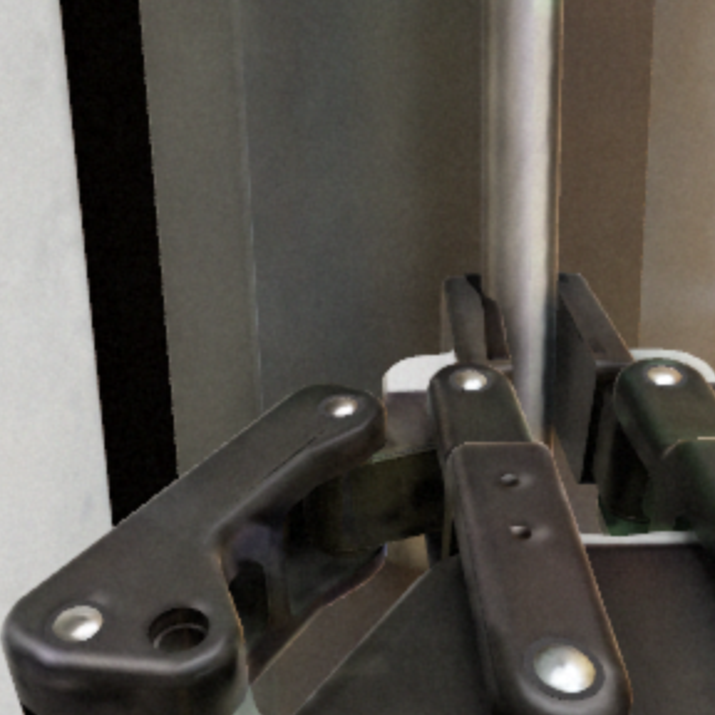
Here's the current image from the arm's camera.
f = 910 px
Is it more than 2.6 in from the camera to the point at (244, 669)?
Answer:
Yes.
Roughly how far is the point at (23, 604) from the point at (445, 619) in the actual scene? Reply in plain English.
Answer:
It's about 1.7 in.
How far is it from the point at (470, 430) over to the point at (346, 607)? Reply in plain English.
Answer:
Roughly 2.8 in in a straight line.
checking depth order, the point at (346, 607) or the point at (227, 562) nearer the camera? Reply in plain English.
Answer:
Closer: the point at (227, 562)
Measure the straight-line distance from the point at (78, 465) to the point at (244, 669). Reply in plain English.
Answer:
Close to 3.4 in.
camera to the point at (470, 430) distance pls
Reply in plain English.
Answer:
It's 4.5 in away.
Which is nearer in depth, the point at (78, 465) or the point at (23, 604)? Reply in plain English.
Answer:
Should be the point at (23, 604).
